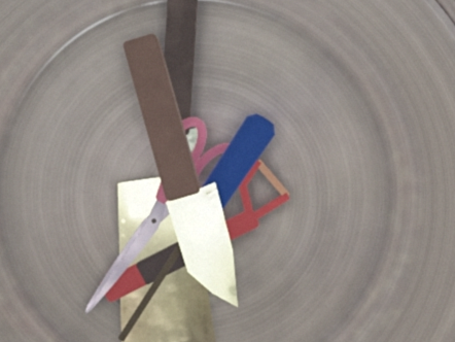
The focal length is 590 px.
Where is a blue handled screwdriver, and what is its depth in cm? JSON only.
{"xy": [248, 133], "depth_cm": 47.4}
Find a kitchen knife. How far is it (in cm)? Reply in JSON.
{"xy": [151, 71], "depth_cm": 46.4}
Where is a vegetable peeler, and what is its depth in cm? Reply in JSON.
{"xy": [252, 217], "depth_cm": 49.7}
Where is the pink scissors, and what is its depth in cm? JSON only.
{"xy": [143, 233], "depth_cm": 49.1}
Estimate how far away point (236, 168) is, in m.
0.475
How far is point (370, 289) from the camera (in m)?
0.522
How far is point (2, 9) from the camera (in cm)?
39.5
